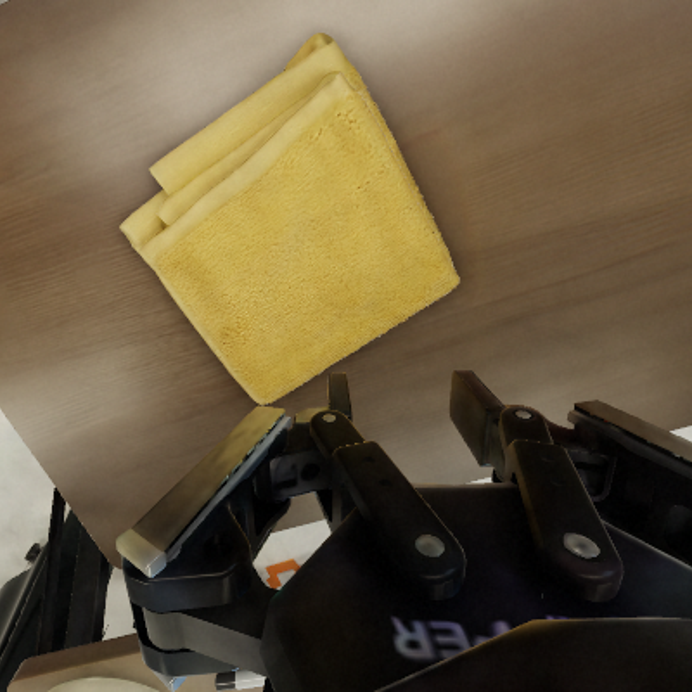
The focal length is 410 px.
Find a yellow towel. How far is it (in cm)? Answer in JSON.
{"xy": [308, 179], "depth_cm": 26.2}
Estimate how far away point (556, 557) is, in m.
0.07
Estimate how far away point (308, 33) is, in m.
0.25
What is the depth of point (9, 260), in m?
0.31
